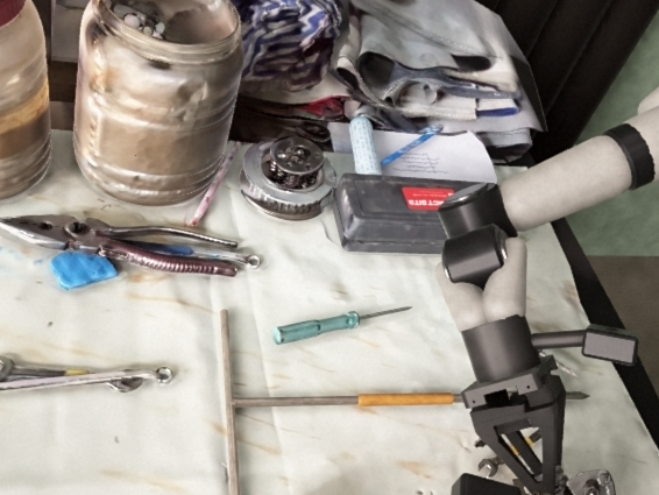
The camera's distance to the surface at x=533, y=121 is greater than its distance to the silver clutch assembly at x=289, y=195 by 23.7 centimetres.
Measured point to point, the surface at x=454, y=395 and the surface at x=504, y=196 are 19.4 centimetres apart.
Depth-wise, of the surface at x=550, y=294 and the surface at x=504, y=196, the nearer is the surface at x=504, y=196.
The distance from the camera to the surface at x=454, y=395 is 71.1 centimetres.
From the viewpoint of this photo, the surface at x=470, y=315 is 62.5 centimetres away.
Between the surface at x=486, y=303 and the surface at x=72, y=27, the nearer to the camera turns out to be the surface at x=486, y=303.
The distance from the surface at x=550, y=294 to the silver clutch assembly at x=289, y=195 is 32.0 centimetres.
